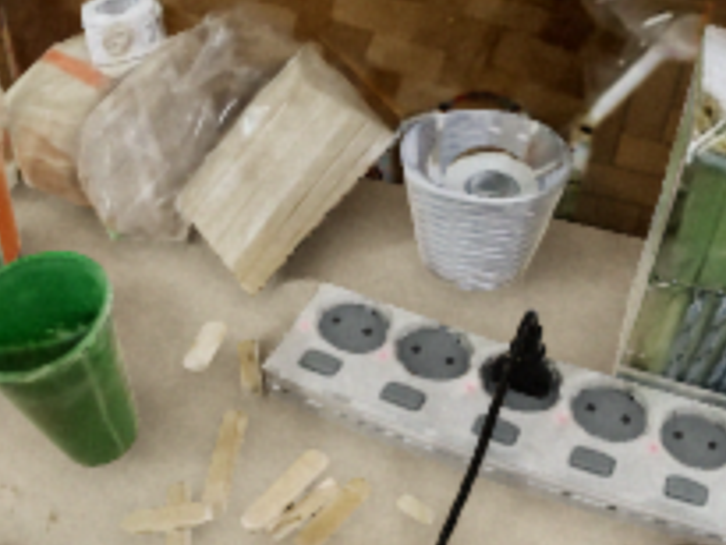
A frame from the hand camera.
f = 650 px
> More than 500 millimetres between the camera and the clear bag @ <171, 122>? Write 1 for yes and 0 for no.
0
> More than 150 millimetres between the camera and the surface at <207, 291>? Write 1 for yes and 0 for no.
1
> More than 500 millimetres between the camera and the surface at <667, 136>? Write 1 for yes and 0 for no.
0
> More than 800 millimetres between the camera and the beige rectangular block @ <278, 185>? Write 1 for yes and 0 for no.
0
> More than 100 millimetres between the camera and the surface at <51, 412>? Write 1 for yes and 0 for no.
1
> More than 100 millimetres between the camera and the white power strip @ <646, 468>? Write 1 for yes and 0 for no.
1
